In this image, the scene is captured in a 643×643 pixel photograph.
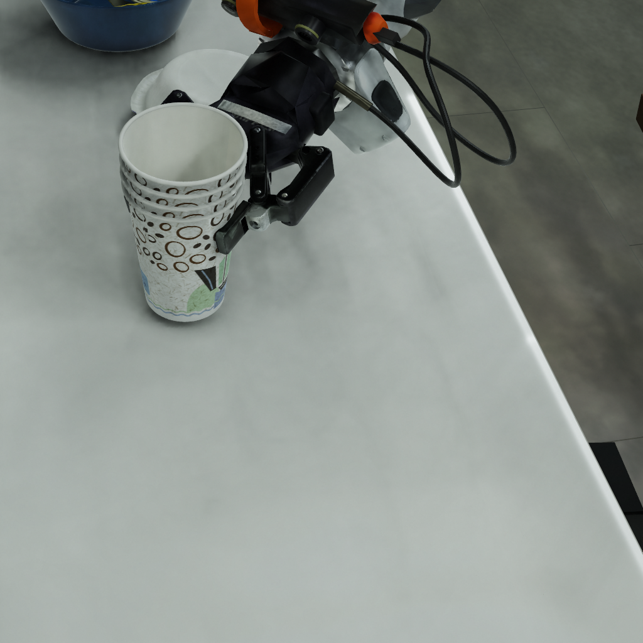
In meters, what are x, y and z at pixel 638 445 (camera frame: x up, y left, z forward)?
(-0.194, -0.496, 2.140)

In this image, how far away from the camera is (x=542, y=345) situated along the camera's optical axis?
2301 mm

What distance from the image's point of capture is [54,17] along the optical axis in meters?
1.28

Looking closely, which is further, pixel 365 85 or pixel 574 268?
pixel 574 268

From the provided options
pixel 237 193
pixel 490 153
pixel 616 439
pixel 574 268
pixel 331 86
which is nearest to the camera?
pixel 237 193

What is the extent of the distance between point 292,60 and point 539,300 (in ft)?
4.74

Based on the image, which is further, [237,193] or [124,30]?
[124,30]

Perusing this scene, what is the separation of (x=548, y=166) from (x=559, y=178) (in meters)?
0.04

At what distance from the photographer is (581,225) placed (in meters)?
2.55

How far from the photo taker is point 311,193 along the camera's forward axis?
97.4 cm

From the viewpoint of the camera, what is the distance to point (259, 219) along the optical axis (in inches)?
37.66

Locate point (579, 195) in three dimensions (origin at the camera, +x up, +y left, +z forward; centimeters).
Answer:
(24.1, -49.3, 261.7)

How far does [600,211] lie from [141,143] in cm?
175.4

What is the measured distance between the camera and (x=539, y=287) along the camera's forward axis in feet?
7.91

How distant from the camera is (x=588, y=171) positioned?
2.68 metres

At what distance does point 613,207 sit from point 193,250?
177.1cm

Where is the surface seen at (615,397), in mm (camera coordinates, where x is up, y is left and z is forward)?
(-123, -476, 2217)

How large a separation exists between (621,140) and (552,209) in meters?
0.29

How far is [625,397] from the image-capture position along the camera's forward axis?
2.22 meters

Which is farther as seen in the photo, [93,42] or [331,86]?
[93,42]

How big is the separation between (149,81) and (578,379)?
1.20m

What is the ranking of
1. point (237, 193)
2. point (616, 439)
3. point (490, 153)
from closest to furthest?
point (237, 193)
point (616, 439)
point (490, 153)

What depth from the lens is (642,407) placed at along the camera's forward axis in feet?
7.22
